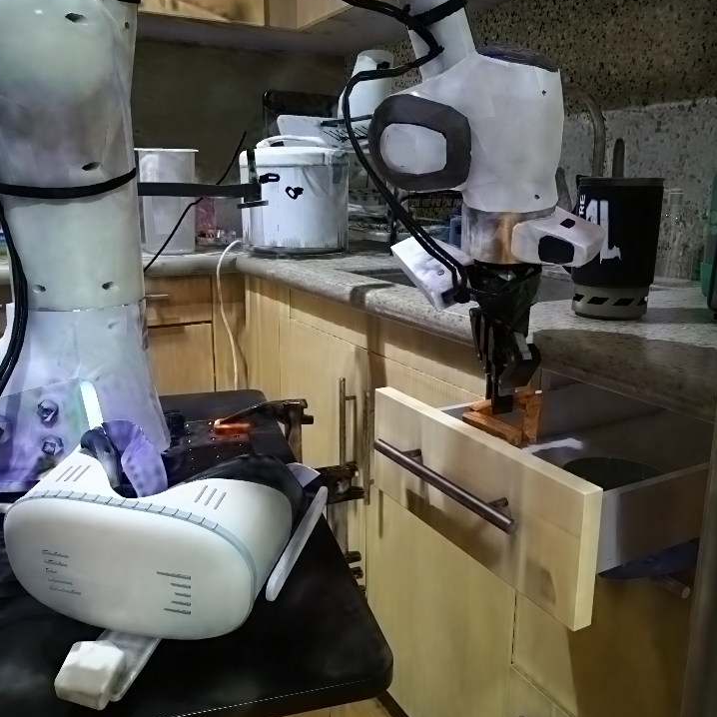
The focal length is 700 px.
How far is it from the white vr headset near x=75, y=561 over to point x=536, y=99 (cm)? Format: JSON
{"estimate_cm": 48.6}
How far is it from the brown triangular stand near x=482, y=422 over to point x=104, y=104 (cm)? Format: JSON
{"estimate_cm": 45.8}
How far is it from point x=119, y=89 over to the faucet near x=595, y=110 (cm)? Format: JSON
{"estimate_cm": 108.1}
